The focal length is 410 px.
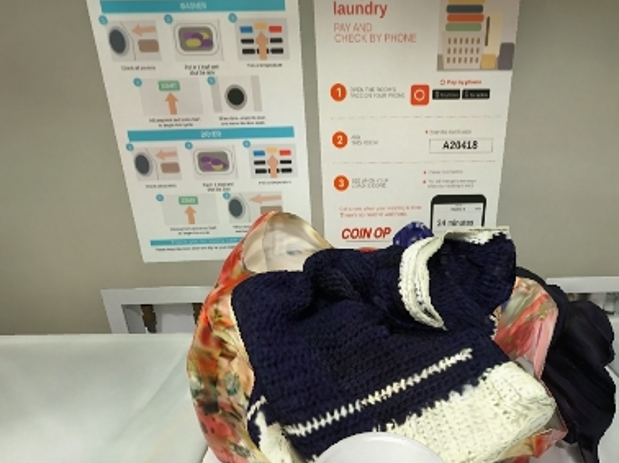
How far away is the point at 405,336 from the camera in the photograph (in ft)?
1.346

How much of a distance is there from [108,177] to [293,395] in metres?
0.757

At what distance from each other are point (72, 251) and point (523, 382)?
3.311ft

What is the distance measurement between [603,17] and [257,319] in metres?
0.893

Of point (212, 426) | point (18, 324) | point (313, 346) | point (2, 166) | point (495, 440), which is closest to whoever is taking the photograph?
point (495, 440)

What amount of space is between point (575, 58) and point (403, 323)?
0.735m

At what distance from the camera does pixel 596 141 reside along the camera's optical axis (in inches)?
32.57

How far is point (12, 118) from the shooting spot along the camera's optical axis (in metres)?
0.957

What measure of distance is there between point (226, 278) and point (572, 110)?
80.0 centimetres

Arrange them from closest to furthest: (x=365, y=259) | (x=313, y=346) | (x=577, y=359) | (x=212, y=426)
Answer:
(x=313, y=346) → (x=365, y=259) → (x=212, y=426) → (x=577, y=359)

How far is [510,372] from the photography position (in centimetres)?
35.5

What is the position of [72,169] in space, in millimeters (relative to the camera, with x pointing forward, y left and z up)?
(976, 491, 126)

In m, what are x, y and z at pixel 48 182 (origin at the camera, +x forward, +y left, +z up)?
(0.991, 0.548, 0.099)

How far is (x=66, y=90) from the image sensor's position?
0.928 meters

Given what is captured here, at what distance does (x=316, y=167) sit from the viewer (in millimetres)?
915

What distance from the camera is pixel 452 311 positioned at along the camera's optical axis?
0.463m

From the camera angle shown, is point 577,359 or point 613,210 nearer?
point 577,359

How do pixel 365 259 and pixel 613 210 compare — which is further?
pixel 613 210

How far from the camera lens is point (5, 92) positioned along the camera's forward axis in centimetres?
94.3

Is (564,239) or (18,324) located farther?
(18,324)

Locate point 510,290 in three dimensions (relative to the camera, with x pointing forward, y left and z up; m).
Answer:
(0.467, -0.253, -0.075)

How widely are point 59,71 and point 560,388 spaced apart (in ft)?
3.520

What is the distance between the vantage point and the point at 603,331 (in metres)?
0.679
